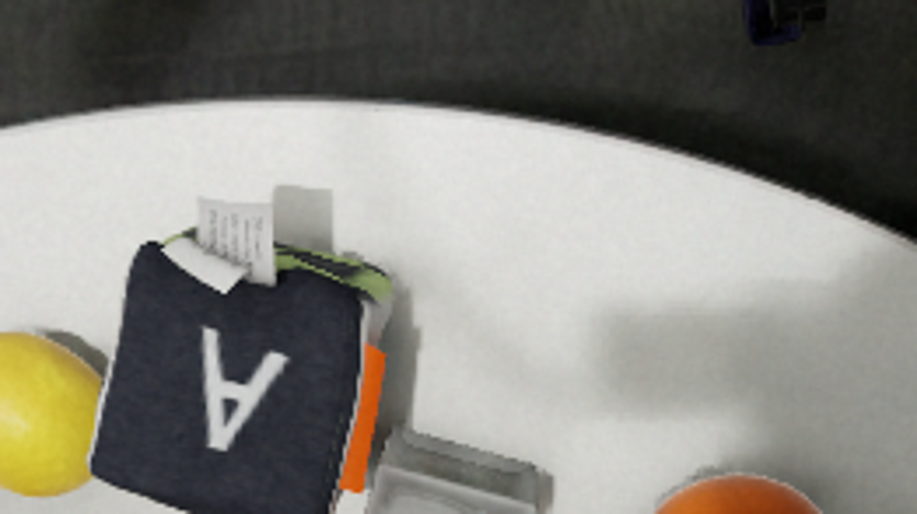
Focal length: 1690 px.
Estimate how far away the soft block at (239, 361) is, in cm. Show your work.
Physical size ≈ 8.1 cm
Endpoints: (115, 339), (380, 387)
Size in the image = √((380 − 115)² + (387 − 339)²) = 269 px
Distance = focal length × physical size / size in the image = 1690 × 8.1 / 269 = 50.9 cm
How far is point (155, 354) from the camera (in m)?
0.512
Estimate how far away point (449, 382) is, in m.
0.594
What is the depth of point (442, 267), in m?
0.582
